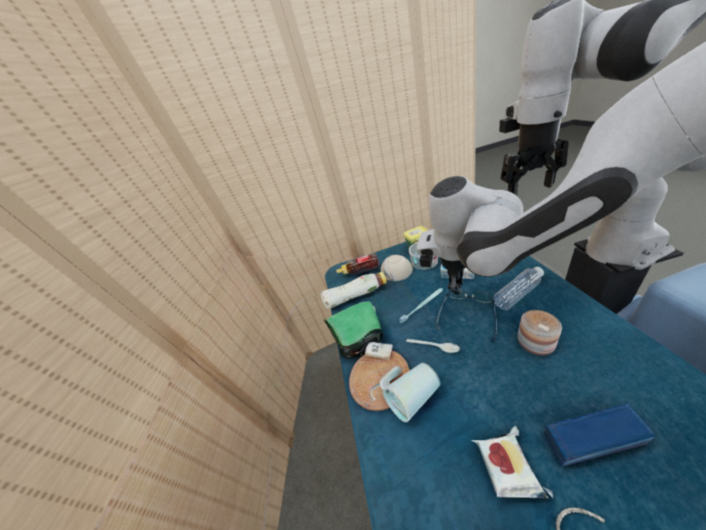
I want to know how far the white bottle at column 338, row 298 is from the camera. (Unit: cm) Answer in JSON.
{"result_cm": 84.8}
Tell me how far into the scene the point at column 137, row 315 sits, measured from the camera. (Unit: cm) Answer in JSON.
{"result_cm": 77.1}
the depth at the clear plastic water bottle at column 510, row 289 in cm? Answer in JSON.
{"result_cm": 65.1}
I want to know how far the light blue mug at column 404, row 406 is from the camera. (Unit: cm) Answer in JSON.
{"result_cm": 48.5}
